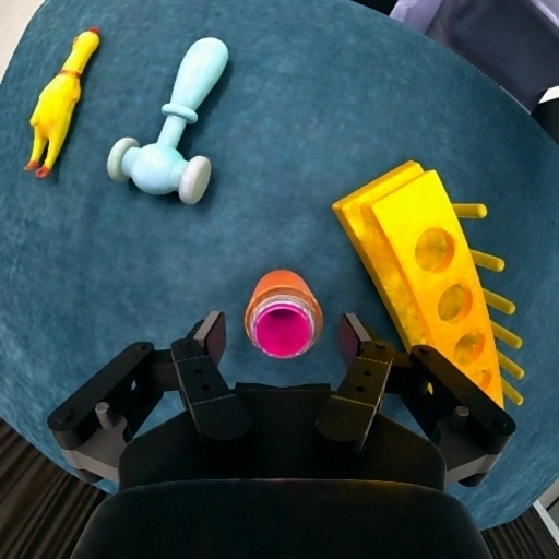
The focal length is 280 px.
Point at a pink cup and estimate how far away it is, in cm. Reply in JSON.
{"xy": [277, 324], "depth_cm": 19.3}
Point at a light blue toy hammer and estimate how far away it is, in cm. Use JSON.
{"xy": [149, 170], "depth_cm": 15.6}
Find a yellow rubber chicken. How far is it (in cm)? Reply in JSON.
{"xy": [50, 105], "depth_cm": 14.6}
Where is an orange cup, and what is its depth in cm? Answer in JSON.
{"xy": [283, 277], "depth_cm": 17.5}
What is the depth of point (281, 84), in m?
0.17
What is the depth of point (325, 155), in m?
0.18
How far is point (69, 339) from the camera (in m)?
0.23
